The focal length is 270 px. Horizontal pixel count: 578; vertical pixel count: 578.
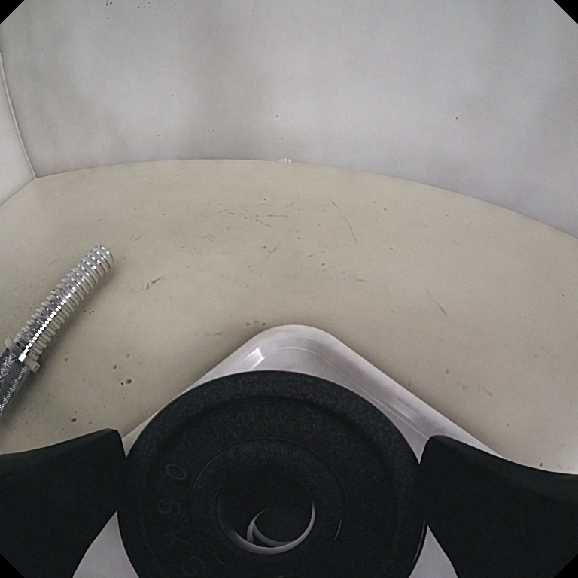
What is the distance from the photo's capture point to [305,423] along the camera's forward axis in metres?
0.074

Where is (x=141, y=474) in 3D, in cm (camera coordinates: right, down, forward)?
(-4.3, 5.4, 5.8)

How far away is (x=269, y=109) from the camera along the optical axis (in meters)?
0.299

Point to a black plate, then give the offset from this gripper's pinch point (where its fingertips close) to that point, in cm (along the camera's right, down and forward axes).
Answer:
(371, 525), offset (2.8, 0.9, -1.4)

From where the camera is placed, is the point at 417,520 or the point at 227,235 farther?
the point at 227,235

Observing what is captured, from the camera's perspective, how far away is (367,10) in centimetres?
17.3

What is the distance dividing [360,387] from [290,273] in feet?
0.325

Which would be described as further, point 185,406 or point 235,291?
point 235,291

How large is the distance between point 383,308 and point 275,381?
0.375ft

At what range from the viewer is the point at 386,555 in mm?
42

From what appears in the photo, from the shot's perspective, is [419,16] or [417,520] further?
[419,16]

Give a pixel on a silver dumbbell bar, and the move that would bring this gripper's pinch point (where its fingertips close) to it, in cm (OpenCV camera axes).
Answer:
(22, 345), offset (-18.1, -1.4, 5.7)

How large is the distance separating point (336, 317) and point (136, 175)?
392 millimetres

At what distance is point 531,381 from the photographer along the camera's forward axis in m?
0.124

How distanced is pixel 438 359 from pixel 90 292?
26.9cm

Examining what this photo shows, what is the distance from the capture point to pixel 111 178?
0.371 m

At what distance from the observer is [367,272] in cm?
19.7

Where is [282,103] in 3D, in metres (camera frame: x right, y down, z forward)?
(-0.008, -0.237, 0.289)

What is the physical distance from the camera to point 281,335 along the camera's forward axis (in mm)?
144
